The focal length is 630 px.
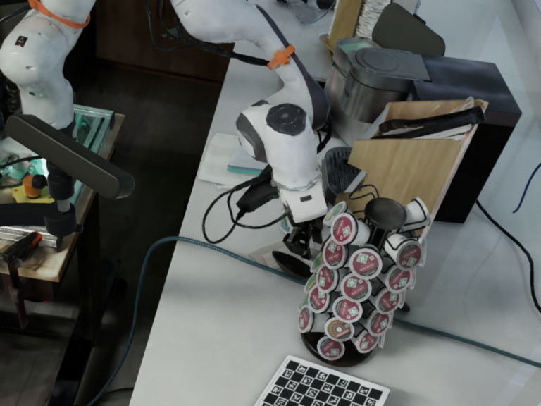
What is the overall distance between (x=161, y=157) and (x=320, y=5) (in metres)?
1.047

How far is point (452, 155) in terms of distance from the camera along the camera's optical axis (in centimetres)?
106.3

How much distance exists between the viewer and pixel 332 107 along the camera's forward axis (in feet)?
5.526

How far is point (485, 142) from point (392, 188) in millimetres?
318

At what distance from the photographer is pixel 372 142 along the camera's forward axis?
3.709ft

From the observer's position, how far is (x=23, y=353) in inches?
80.59

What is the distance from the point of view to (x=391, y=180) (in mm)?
1155

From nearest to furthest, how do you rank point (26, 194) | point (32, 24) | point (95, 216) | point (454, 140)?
point (454, 140), point (32, 24), point (26, 194), point (95, 216)

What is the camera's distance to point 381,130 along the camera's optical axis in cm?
124.6

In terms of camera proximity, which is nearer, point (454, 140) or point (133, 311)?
point (454, 140)

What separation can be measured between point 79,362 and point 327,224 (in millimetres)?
1190

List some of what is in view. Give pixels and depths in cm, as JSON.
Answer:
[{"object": "black serving spoon", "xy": [297, 268], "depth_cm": 132.5}, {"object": "coffee pod carousel", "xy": [394, 211], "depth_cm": 99.3}]

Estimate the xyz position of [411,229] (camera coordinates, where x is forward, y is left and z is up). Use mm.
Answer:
(1032, -231, -43)

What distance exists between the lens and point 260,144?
43.59 inches

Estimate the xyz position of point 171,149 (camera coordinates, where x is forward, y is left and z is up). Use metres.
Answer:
(2.918, 0.457, 0.249)

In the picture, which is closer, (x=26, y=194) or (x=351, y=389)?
(x=351, y=389)

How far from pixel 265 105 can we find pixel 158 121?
6.591ft

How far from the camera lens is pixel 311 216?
1111mm
